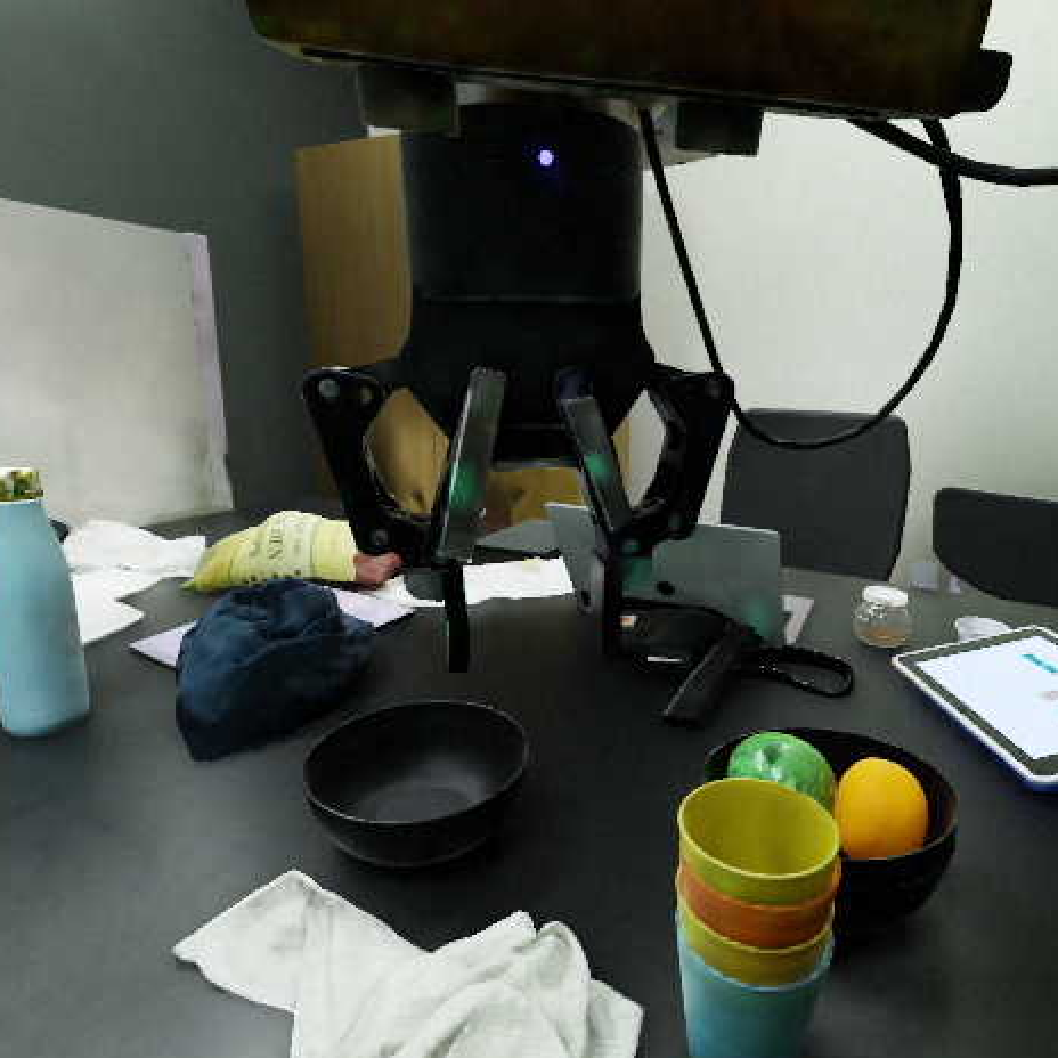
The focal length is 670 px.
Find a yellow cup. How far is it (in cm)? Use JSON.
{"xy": [719, 833], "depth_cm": 36.8}
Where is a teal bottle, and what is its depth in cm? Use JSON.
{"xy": [33, 671], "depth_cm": 63.2}
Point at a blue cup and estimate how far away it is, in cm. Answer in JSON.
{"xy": [733, 1029], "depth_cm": 32.0}
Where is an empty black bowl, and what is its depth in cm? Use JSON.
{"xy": [438, 762], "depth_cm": 59.8}
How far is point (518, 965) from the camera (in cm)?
37.7
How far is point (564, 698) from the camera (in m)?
0.748
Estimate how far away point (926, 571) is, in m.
1.484
